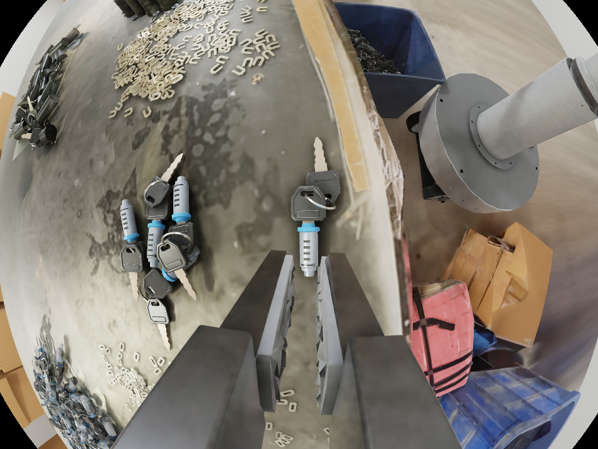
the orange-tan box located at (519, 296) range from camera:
71.6cm
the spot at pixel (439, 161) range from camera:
66.0cm
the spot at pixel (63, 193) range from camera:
19.0cm
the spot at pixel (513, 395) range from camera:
31.2cm
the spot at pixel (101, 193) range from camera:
18.5cm
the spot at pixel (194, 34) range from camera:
18.6cm
